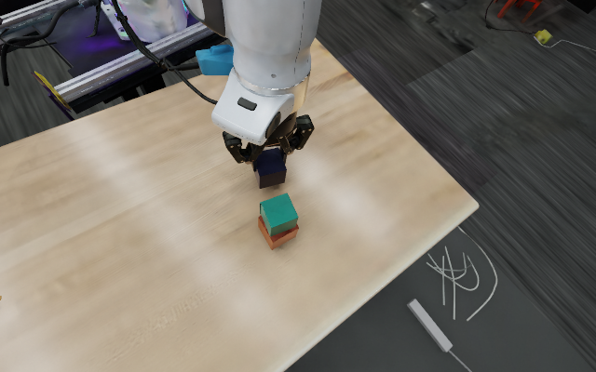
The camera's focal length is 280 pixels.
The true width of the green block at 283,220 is 5.5 centimeters.
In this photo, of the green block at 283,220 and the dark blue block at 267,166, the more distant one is the dark blue block.
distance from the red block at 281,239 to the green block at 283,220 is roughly 5.9 centimeters
